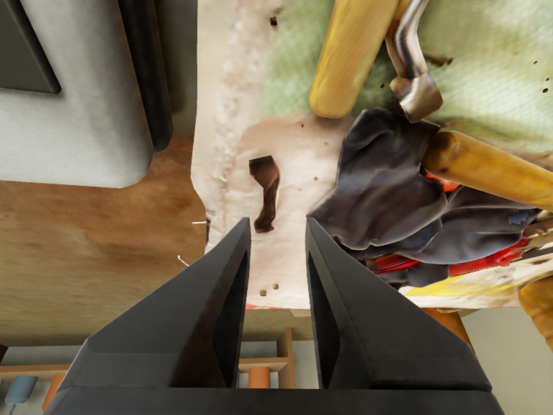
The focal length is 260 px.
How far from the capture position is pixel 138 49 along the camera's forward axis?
27.1 centimetres

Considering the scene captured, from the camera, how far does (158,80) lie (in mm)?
312

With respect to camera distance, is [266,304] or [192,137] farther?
[192,137]

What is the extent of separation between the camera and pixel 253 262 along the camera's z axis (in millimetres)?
233

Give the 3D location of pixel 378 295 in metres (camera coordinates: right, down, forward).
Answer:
(0.023, 0.020, 0.060)

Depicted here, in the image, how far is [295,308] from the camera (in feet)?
1.042

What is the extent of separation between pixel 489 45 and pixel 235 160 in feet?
0.388

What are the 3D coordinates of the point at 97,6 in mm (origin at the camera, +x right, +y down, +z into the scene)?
(-130, -146, 191)

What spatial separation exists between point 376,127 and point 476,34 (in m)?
0.046

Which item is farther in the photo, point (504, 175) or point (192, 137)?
point (192, 137)

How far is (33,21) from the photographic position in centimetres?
17.5

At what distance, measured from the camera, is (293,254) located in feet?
0.741

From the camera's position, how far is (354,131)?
12.4 centimetres

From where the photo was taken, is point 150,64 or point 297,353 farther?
point 297,353

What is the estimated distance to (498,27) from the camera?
0.098 metres

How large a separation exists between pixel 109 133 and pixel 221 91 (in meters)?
0.197

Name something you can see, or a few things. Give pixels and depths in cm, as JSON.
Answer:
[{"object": "dark brown spanner", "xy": [263, 166], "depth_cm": 14.0}]

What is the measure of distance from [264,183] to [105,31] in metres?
0.183
